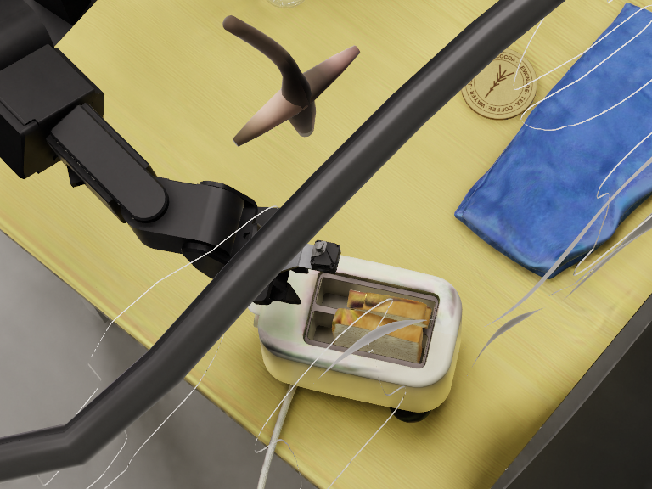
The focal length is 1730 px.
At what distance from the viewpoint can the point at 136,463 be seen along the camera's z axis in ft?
9.18

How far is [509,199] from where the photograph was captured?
6.865ft

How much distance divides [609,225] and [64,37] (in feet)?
2.39

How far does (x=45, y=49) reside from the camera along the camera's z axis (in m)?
1.76

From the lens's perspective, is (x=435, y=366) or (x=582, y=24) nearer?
(x=435, y=366)

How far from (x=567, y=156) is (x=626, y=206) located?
0.09m

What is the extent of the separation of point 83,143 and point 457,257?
1.897 feet

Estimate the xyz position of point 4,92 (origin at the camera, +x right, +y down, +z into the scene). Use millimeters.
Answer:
(-322, -153, 1727)

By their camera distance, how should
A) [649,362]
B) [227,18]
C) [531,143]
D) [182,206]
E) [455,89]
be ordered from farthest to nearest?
[649,362]
[531,143]
[182,206]
[455,89]
[227,18]

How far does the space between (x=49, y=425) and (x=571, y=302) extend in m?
1.07

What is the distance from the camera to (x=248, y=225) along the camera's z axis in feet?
5.65

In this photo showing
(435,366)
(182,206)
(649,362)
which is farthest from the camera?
(649,362)

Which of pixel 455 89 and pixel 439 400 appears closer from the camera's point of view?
pixel 455 89

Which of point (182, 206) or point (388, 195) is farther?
point (388, 195)

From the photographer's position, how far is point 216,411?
281.7 centimetres

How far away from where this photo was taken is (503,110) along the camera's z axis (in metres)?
2.16

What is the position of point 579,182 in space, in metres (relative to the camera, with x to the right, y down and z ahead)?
(0.306, -0.075, 2.101)

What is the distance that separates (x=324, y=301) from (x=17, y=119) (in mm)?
470

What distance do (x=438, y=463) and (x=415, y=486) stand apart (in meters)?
0.04

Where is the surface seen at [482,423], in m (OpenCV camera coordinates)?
(0.186, 0.212, 2.057)

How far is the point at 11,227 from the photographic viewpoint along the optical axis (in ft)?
7.03

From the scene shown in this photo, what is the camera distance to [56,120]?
5.677 feet

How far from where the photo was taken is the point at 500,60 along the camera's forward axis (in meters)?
2.17
